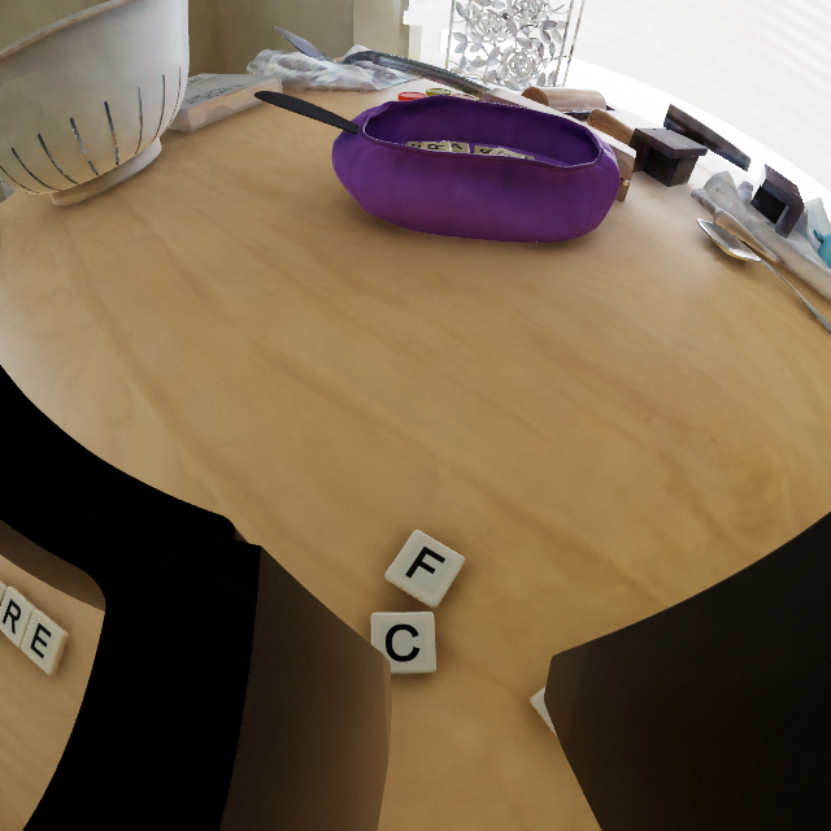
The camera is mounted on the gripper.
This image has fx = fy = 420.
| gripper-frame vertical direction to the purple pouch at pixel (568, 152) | up |
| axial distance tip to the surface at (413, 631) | 0.05 m |
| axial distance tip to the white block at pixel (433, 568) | 0.06 m |
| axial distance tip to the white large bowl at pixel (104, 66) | 0.12 m |
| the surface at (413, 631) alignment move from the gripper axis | 0.01 m to the left, 0.02 m down |
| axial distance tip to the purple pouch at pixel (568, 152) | 0.20 m |
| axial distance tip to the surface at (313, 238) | 0.16 m |
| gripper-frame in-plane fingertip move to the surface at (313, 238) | 0.07 m to the left, 0.13 m up |
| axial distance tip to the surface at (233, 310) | 0.13 m |
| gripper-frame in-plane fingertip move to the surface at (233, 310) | 0.10 m to the left, 0.09 m up |
